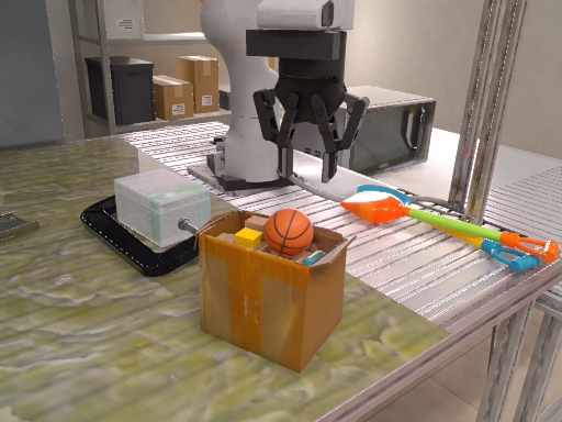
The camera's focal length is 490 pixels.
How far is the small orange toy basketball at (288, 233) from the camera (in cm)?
60.0
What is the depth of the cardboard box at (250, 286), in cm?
64.8
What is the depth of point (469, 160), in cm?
105.1
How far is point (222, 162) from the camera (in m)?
1.195
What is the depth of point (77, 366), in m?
0.590
